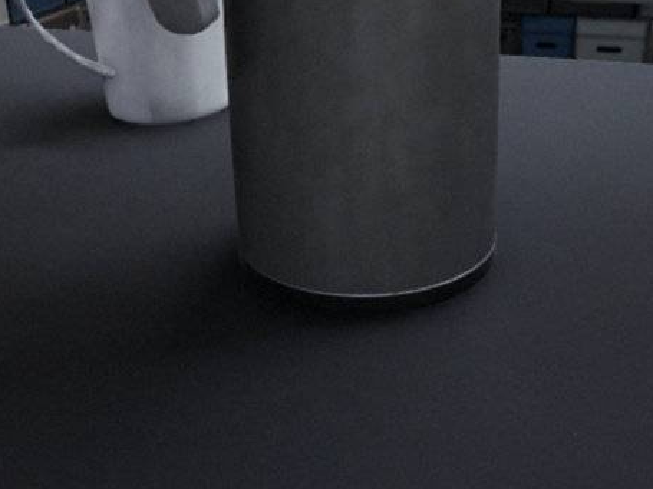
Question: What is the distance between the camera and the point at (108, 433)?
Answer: About 25.4 centimetres from the camera.

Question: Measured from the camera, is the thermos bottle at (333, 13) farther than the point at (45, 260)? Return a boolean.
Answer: False

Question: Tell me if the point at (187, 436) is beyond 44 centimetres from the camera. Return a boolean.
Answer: False

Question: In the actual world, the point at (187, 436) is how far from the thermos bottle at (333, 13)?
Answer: I get 12.8 centimetres.

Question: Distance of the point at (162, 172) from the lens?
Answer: The camera is 42.8 centimetres from the point at (162, 172).

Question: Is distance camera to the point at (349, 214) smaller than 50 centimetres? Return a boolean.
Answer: True

